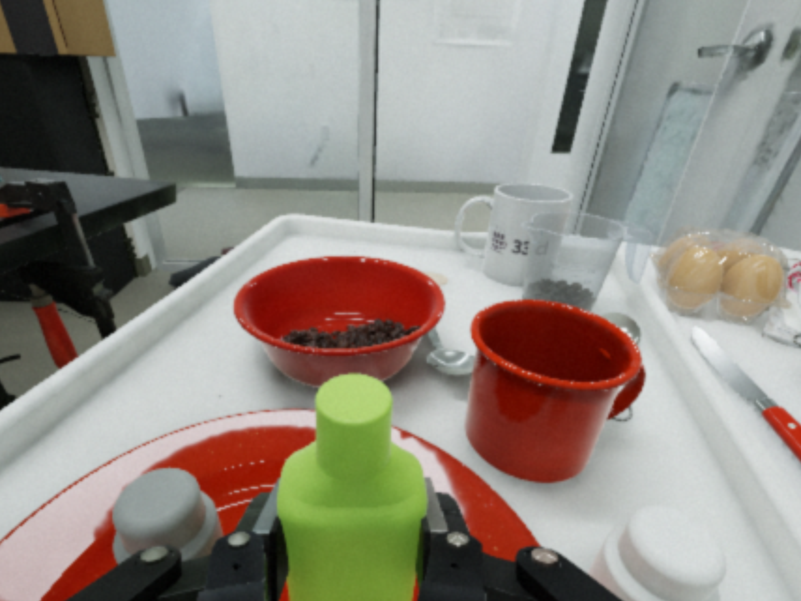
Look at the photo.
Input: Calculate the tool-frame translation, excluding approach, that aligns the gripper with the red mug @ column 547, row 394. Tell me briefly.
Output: Shift 96mm right and 21mm up.
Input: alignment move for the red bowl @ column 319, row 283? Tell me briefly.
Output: You'd go 41mm left and 79mm up.
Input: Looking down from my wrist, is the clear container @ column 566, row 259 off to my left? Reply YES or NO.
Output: NO
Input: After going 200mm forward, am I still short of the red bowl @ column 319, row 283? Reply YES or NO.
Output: YES
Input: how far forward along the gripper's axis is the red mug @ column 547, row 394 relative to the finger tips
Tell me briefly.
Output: Something like 73mm.
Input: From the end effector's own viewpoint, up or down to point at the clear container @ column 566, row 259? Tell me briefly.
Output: Nudge it up.
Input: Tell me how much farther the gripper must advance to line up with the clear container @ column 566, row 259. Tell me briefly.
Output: 249mm from the fingertips.
